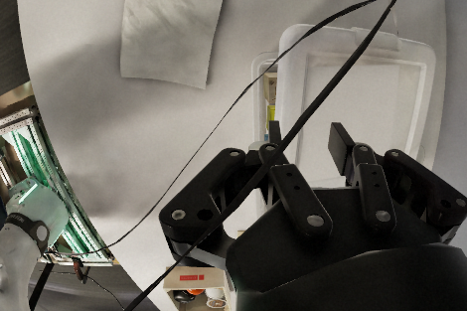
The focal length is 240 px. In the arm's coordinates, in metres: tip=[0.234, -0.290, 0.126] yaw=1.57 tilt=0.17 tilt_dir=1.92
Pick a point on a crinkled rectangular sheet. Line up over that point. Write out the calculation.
Crinkled rectangular sheet: pixel (190, 10)
Spot straight below the gripper: (284, 110)
Gap right in the picture ≈ -0.098 m
Gap up in the picture ≈ 0.106 m
Picture right, in the arm's axes = (cos(yaw), sin(yaw)) = (cos(1.57), sin(1.57)) = (0.001, 1.000)
Picture up, in the arm's axes = (-sin(yaw), cos(yaw)) = (-1.000, 0.001)
Move = gap right × picture right + gap up × picture up = -0.098 × (0.001, 1.000) + 0.106 × (-1.000, 0.001) = (-0.106, -0.098) m
Goal = tip + move = (0.234, -0.290) + (-0.106, -0.098) = (0.128, -0.388) m
Distance to move = √((-0.106)² + (-0.098)²) = 0.144 m
Lined up to begin with (within 0.02 m)? 0.144 ≥ 0.02, so no
